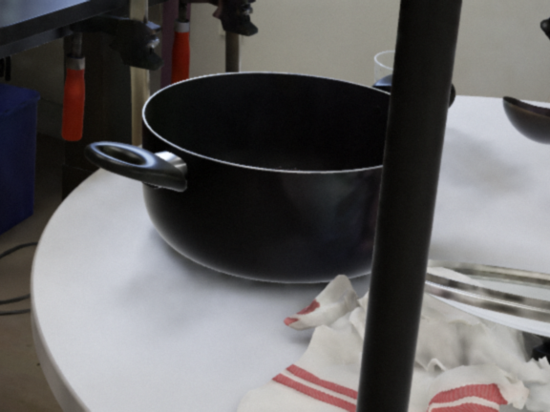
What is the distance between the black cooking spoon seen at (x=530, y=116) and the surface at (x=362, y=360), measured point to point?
0.483 meters

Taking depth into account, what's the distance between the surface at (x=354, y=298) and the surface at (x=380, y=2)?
1.737 meters

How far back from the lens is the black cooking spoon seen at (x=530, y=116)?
0.998 meters

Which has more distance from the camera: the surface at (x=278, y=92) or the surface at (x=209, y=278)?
the surface at (x=278, y=92)

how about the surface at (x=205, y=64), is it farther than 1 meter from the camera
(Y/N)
Y

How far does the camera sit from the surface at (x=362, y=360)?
0.580 meters

